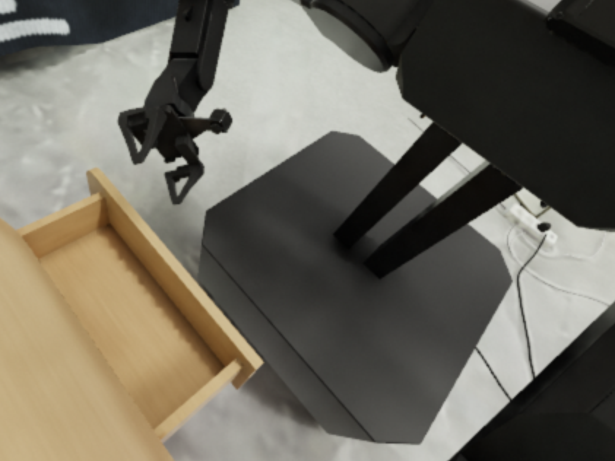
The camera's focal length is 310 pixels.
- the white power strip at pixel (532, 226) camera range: 1394 mm
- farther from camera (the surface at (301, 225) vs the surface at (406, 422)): the surface at (301, 225)
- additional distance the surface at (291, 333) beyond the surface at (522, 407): 301 mm
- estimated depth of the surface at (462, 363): 736 mm
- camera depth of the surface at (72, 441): 280 mm
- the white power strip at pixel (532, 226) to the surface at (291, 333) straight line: 1163 mm
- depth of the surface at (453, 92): 340 mm
